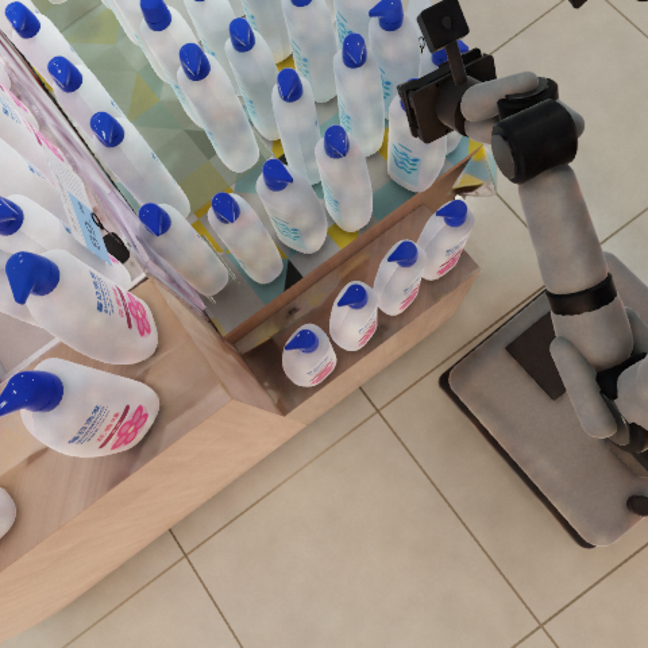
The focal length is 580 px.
- depth of the white pump bottle at (165, 222)
Tell me briefly.
- Around 760 millimeters.
- Jaw opening for the white pump bottle at (165, 222)? Tell me briefly.
- Around 60 millimeters across.
